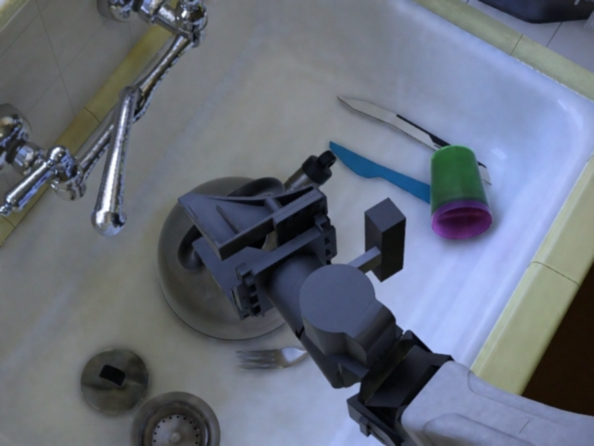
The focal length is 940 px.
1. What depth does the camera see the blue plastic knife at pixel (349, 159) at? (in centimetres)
I'd estimate 123.8 cm.
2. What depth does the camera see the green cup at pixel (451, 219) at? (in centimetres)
I'd estimate 120.8 cm.
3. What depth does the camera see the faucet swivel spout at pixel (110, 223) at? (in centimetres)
I'd estimate 78.8 cm.
